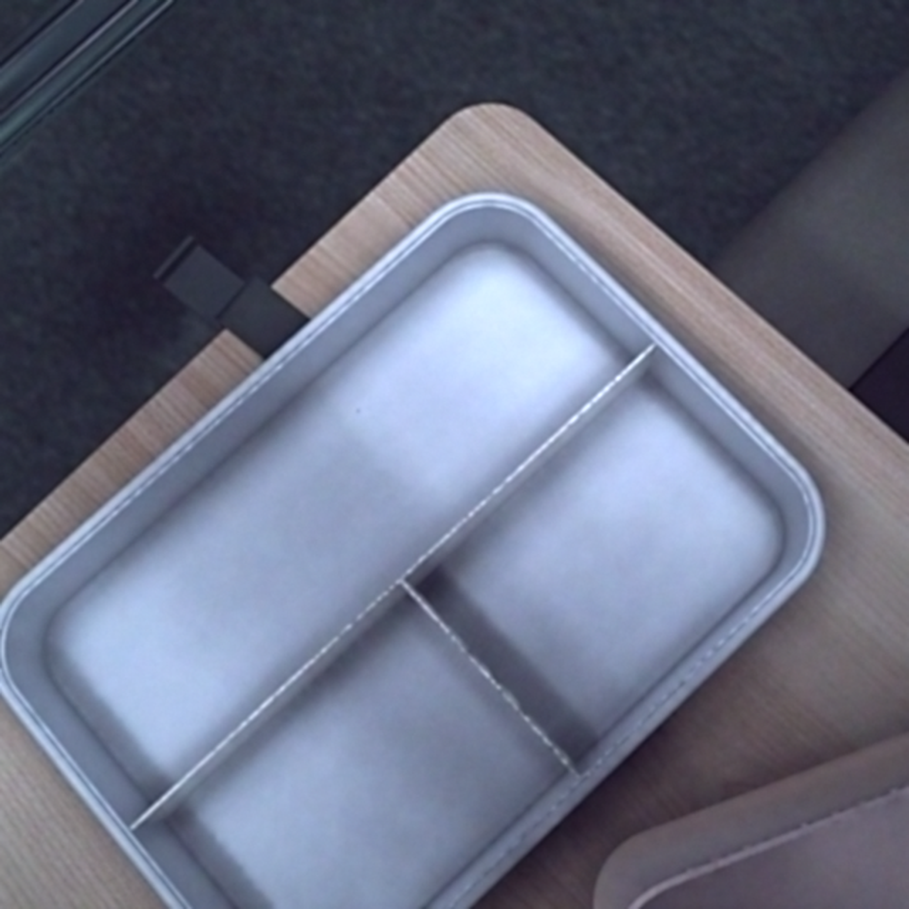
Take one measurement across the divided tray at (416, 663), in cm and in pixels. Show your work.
Physical size ~ 22.1 cm
Edges: (123, 851), (686, 351)
Size in pixels = sqrt((686 - 123)**2 + (851 - 351)**2) = 753 px
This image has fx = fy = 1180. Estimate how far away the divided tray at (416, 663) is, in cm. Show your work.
Depth = focal length * physical size / size in pixels = 1180 * 22.1 / 753 = 34.6 cm
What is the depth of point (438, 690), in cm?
36.1
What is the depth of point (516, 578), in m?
0.366
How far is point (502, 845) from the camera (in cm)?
33.4
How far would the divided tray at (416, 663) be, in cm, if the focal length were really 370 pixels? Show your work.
Depth = focal length * physical size / size in pixels = 370 * 22.1 / 753 = 10.9 cm
